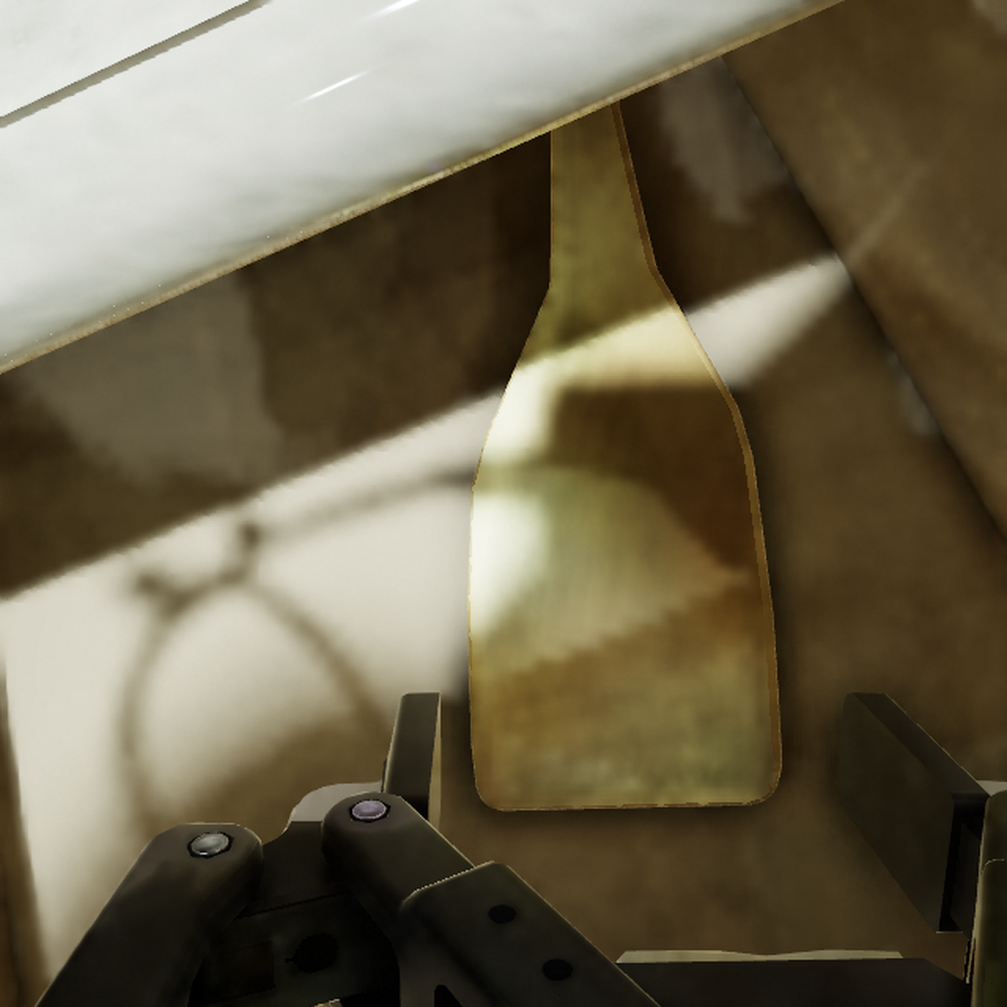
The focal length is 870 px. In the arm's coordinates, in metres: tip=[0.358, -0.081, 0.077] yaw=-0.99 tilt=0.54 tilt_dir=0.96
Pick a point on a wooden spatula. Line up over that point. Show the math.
Wooden spatula: at (642, 579)
Going straight down, the gripper lands at: (637, 723)
Gap right in the image ≈ 0.003 m
Gap up in the image ≈ 0.028 m
Image right, in the arm's axes = (cos(yaw), sin(yaw)) = (cos(-0.99), sin(-0.99)) = (0.549, -0.836)
Image up, in the arm's axes = (-sin(yaw), cos(yaw)) = (0.836, 0.549)
Move = gap right × image right + gap up × image up = 0.003 × (0.549, -0.836) + 0.028 × (0.836, 0.549) = (0.025, 0.013) m
Target = tip + move = (0.358, -0.081) + (0.025, 0.013) = (0.383, -0.068) m
Length of the move = √(0.025² + 0.013²) = 0.028 m
Already lined up (within 0.02 m)? 0.028 ≥ 0.02, so no
